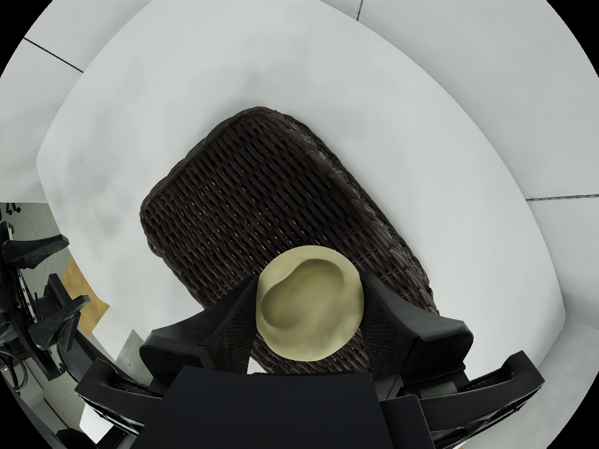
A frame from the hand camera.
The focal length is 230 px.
Tell me how far into the scene point (453, 55) sits, measured from the camera. roughly 7.3 inches
Find the real distance, not the image one, between point (363, 387) and point (453, 55). roughly 13.4 inches
What depth would a depth sensor at the camera report for point (185, 13)? roughly 9.6 inches
Need depth of point (363, 387) from the camera. roughly 1.0 inches
How far away from the viewer does point (323, 51) sit? roughly 9.6 inches
